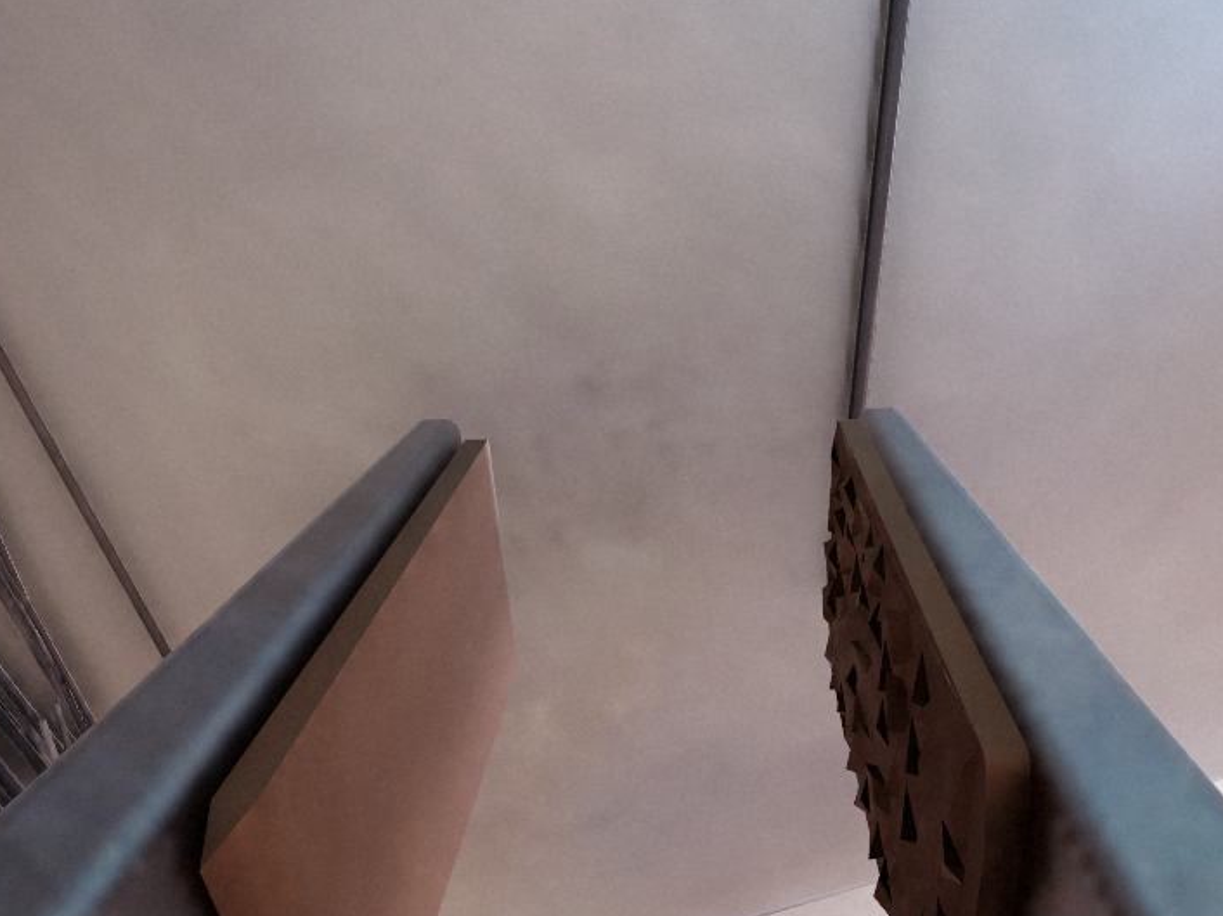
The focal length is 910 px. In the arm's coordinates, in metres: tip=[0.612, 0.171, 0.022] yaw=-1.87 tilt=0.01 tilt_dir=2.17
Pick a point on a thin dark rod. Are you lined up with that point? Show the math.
Thin dark rod: pixel (884, 170)
Going straight down, the gripper lands at: (681, 365)
Offset right in the picture ≈ 0.031 m
Offset up in the picture ≈ 0.029 m
Picture right, in the arm's axes = (cos(yaw), sin(yaw)) = (cos(-1.87), sin(-1.87)) = (-0.295, -0.956)
Picture up, in the arm's axes = (-sin(yaw), cos(yaw)) = (0.956, -0.295)
Move = offset right × picture right + offset up × picture up = 0.031 × (-0.295, -0.956) + 0.029 × (0.956, -0.295) = (0.019, -0.038) m
Goal = tip + move = (0.612, 0.171) + (0.019, -0.038) = (0.631, 0.133) m
Distance to move = √(0.019² + (-0.038)²) = 0.042 m
Lined up (within 0.02 m)? 0.042 ≥ 0.02, so no
